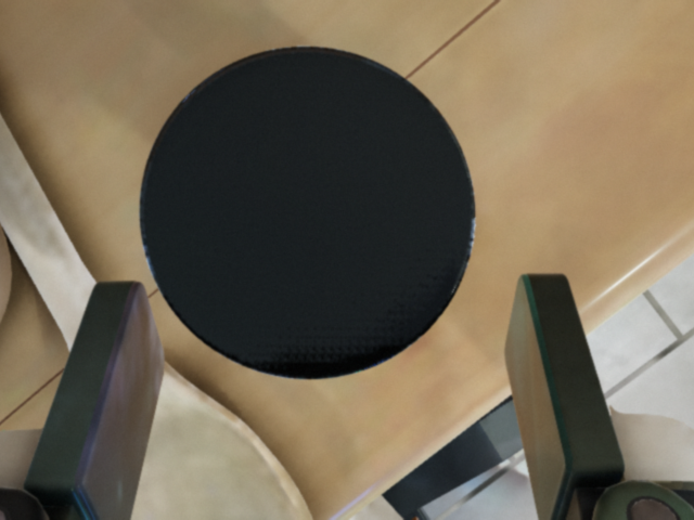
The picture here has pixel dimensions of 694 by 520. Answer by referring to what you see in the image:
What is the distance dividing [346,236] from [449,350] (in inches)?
4.06

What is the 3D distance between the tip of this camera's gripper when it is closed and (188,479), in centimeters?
9.2

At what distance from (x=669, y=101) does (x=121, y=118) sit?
0.440 feet

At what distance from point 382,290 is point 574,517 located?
0.120 feet

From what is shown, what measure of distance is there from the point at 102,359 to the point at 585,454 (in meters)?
0.06

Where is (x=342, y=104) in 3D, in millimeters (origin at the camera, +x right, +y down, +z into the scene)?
(-1, -20, 95)

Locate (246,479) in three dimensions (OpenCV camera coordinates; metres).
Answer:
(-0.025, 0.056, 0.189)

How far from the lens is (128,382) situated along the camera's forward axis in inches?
4.23

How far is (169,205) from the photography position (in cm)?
9.7

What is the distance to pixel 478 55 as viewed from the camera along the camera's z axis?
180 mm

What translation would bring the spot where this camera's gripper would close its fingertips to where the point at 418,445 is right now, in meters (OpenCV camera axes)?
(0.021, 0.043, 0.074)

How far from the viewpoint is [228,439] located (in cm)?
18.5

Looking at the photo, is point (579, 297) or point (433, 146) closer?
point (433, 146)

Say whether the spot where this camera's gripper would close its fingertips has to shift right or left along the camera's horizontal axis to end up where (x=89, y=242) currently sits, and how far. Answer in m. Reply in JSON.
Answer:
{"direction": "left", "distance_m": 0.063}

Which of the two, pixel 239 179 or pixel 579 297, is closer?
pixel 239 179

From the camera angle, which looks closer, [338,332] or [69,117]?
[338,332]

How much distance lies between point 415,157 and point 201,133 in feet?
0.09

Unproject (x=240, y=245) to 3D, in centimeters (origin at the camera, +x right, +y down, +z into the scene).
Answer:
(-1.4, -0.2, 9.8)

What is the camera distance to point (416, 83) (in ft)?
0.59

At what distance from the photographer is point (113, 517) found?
0.326ft

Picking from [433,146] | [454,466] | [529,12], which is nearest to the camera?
[433,146]

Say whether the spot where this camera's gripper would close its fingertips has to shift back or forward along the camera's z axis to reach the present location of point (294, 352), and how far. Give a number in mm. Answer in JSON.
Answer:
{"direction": "back", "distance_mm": 25}

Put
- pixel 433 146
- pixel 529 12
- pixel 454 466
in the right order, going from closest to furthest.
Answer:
1. pixel 433 146
2. pixel 529 12
3. pixel 454 466

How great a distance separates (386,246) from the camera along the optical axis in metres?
0.10

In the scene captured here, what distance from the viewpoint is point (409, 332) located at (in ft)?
0.33

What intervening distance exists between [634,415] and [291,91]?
0.199ft

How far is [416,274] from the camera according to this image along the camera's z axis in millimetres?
99
